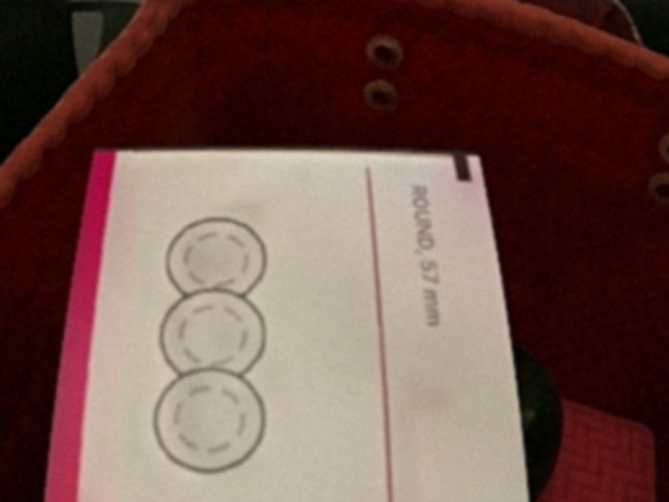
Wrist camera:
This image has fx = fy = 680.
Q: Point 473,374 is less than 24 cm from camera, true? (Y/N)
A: Y
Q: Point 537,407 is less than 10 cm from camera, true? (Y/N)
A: N
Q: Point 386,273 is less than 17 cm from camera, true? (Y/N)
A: Y
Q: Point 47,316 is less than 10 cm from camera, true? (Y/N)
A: N
